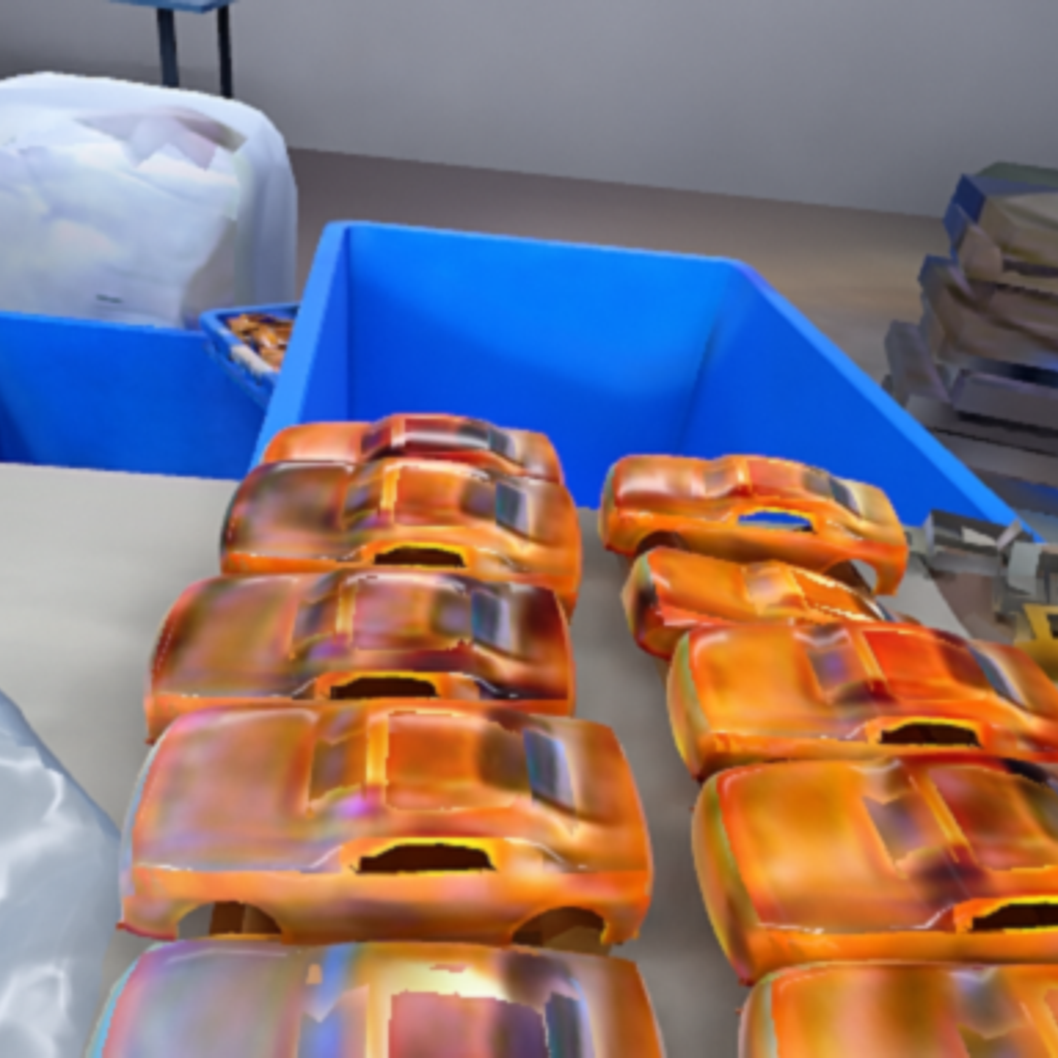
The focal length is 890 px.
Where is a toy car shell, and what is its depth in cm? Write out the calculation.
Location: (706, 505)
Opposite edges: (603, 491), (905, 538)
Span in the image = sqrt((905 - 603)^2 + (538 - 491)^2) = 306 px
Real span: about 12.1 cm
Depth = focal length * real span / span in the image = 890 * 12.1 / 306 = 35.2 cm
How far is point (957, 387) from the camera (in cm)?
135.8
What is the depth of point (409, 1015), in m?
0.184
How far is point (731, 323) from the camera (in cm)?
92.1
